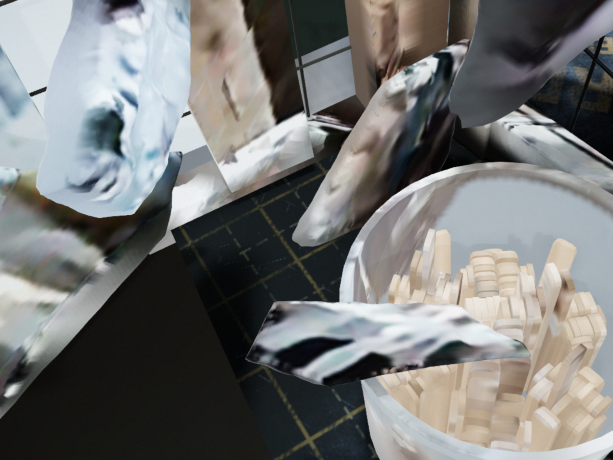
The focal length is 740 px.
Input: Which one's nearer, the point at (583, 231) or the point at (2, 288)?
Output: point at (583, 231)
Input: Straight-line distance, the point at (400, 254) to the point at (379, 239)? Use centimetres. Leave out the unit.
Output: 2.9
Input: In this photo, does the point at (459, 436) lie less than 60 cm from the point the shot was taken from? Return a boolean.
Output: True
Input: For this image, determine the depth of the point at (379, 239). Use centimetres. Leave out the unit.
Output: 32.3
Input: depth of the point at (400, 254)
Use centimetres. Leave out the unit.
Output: 34.8
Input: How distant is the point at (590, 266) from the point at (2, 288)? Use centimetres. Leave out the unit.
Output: 29.8
